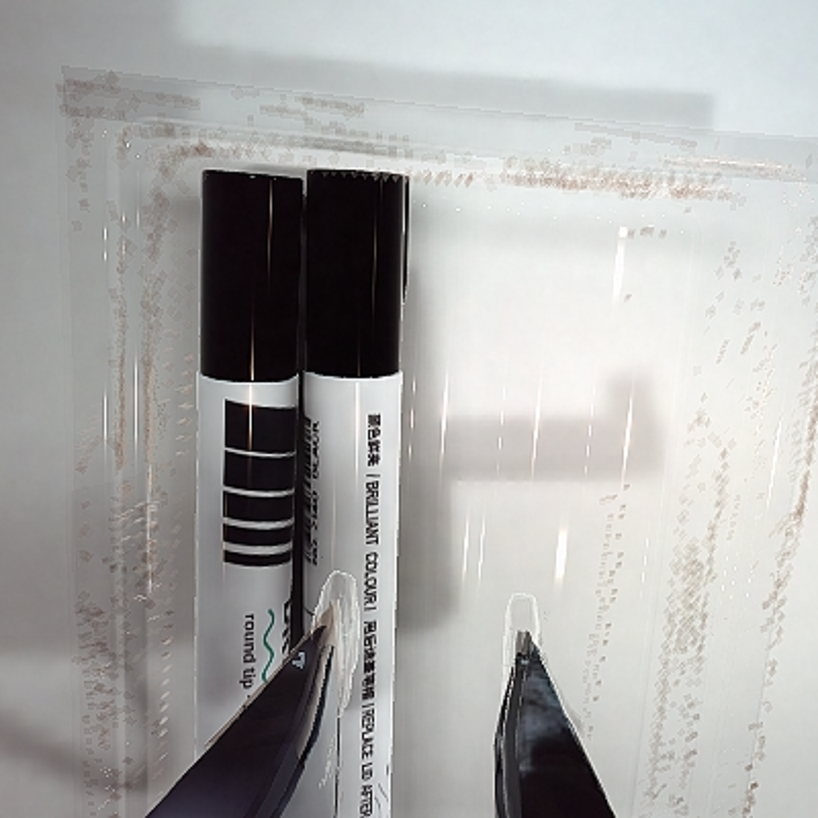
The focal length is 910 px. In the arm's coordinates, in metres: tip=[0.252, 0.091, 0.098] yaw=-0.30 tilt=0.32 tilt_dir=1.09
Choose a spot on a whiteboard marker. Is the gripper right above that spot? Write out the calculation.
Whiteboard marker: at (250, 575)
Going straight down, the gripper lands at: (446, 503)
Gap right in the picture ≈ -0.031 m
Gap up in the picture ≈ -0.008 m
Picture right, in the arm's axes = (cos(yaw), sin(yaw)) = (cos(-0.30), sin(-0.30)) = (0.955, -0.296)
Picture up, in the arm's axes = (-sin(yaw), cos(yaw)) = (0.296, 0.955)
Move = gap right × picture right + gap up × picture up = -0.031 × (0.955, -0.296) + (-0.008) × (0.296, 0.955) = (-0.032, 0.002) m
New position = tip + move = (0.252, 0.091) + (-0.032, 0.002) = (0.220, 0.093) m
Length of the move = √((-0.032)² + 0.002²) = 0.032 m
Lined up (within 0.02 m)? 0.032 ≥ 0.02, so no
